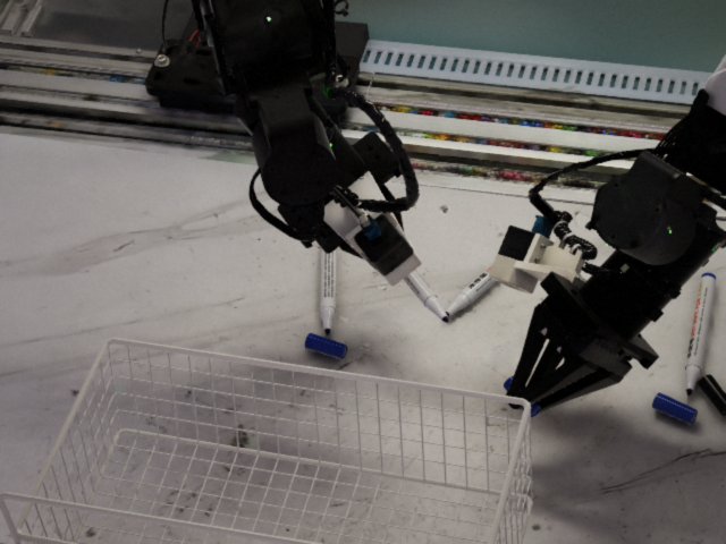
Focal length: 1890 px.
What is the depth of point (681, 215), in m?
1.365
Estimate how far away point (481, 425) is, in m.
1.535
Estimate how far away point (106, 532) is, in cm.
150.5
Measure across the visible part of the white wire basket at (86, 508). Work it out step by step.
Physical size ≈ 27.4 cm
Opposite edges: (56, 440), (530, 440)
Apparent size = 530 - 56 = 474 px
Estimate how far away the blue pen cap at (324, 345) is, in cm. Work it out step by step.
Physical size ≈ 3.7 cm
Opposite edges: (305, 339), (345, 352)
Apparent size = √((345 - 305)² + (352 - 339)²) = 42 px
Distance = focal length × physical size / apparent size = 1890 × 3.7 / 42 = 166.5 cm
